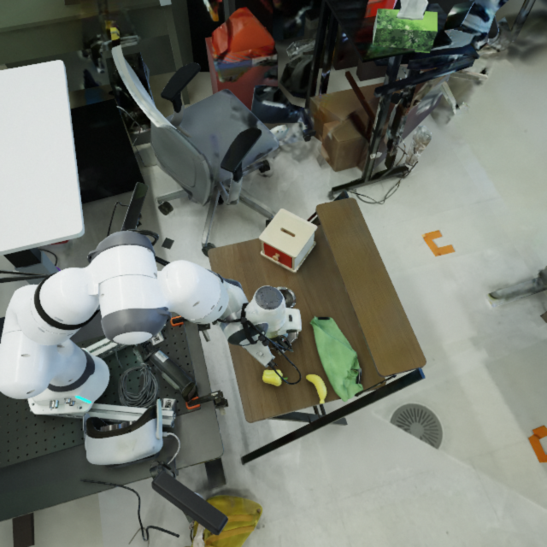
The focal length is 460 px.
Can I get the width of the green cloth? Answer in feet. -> The width across the green cloth works out to 0.4 ft.
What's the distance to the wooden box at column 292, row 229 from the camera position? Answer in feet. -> The image puts the wooden box at column 292, row 229 at a depth of 5.1 ft.
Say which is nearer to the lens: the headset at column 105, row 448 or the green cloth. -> Checking the headset at column 105, row 448 against the green cloth, the one with less depth is the headset.
